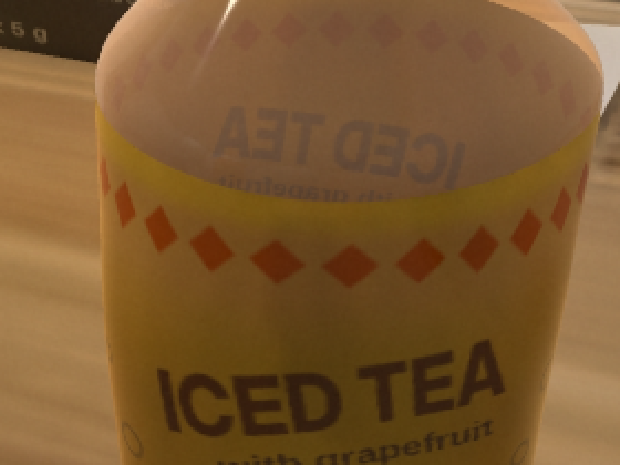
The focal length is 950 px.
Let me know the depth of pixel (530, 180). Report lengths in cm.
10.7
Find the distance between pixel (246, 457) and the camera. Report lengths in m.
0.123
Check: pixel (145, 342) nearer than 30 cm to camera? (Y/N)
Y.
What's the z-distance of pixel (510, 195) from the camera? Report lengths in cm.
10.6
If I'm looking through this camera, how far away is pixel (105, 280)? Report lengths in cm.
12.4
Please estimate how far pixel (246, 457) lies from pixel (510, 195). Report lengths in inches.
1.9
